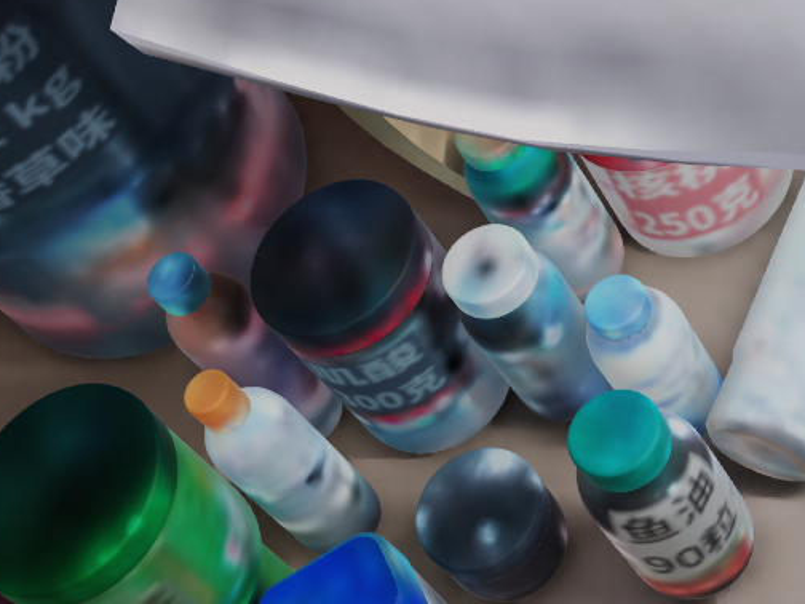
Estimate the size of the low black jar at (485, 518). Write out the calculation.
Real size ≈ 6.9 cm
Edges: (437, 470), (549, 581)
Size in pixels = √((549 − 437)² + (581 − 470)²) = 158 px
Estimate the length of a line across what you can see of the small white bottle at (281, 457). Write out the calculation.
Real size ≈ 4.3 cm
Edges: (246, 495), (311, 426)
Size in pixels = √((311 − 246)² + (495 − 426)²) = 95 px
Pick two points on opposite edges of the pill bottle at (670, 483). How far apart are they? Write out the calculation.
Real size ≈ 5.4 cm
Edges: (605, 533), (712, 453)
Size in pixels = √((712 − 605)² + (533 − 453)²) = 134 px
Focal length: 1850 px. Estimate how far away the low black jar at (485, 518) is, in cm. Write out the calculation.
Distance from the camera = focal length × real size / size in pixels = 1850 × 6.9 / 158 = 80.8 cm
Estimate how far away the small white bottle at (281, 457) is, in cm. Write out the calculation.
Distance from the camera = focal length × real size / size in pixels = 1850 × 4.3 / 95 = 83.7 cm
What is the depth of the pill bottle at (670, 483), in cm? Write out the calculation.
Distance from the camera = focal length × real size / size in pixels = 1850 × 5.4 / 134 = 74.6 cm
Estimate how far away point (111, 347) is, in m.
1.00
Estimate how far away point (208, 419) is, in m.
0.80
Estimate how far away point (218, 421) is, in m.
0.80
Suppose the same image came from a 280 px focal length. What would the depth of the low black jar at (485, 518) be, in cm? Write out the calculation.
Distance from the camera = focal length × real size / size in pixels = 280 × 6.9 / 158 = 12.2 cm
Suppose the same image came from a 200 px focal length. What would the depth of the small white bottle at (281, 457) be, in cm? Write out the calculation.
Distance from the camera = focal length × real size / size in pixels = 200 × 4.3 / 95 = 9.1 cm
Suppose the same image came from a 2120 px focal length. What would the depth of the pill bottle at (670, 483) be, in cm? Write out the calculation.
Distance from the camera = focal length × real size / size in pixels = 2120 × 5.4 / 134 = 85.4 cm
